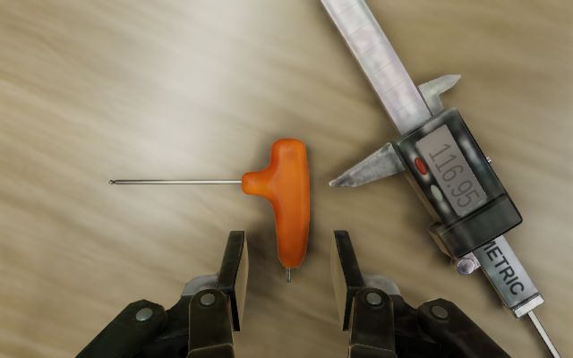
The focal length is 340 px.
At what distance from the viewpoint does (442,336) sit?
0.316 feet

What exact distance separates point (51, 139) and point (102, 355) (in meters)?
0.116

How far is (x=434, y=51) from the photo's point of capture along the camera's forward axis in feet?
0.517

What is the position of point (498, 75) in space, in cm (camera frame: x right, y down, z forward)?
(9.9, -4.8, 15.9)

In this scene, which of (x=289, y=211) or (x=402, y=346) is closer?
(x=402, y=346)

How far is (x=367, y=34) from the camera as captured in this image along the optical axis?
0.491ft

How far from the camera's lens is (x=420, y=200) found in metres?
0.165

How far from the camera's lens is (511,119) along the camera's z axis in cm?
16.1

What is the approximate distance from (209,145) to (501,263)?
0.150 metres

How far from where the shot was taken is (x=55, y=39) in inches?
6.19

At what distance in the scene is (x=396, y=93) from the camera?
6.00 inches

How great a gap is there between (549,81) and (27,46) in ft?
0.800

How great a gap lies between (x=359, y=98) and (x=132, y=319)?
0.127m

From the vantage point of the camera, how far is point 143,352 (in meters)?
0.100

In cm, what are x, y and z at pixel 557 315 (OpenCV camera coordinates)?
(13.7, 6.9, 17.2)

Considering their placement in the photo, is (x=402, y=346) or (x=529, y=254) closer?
(x=402, y=346)

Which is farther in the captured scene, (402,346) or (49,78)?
(49,78)

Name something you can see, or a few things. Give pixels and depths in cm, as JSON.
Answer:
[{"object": "silver caliper", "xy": [450, 173], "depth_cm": 14.9}]
